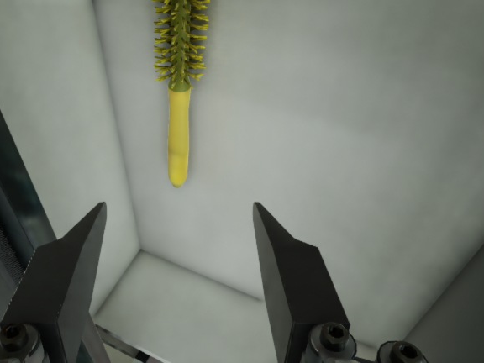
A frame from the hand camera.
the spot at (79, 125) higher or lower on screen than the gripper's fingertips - higher
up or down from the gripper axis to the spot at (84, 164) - down
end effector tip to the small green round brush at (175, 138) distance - 8in
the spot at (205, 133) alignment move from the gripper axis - right: 1in, down: 3in
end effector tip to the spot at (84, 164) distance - 10in
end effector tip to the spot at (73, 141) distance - 9in
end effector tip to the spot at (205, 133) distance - 8in
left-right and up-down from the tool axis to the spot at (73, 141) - left: 4in, down: 3in
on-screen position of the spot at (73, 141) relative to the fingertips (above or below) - above
